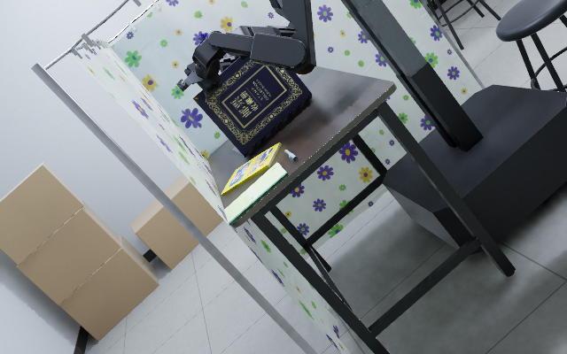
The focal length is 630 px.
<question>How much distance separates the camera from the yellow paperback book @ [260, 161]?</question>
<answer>approximately 2.01 m</answer>
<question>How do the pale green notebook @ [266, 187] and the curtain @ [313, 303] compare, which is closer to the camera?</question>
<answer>the pale green notebook</answer>
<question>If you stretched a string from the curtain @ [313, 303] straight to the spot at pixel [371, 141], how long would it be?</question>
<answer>approximately 0.91 m</answer>
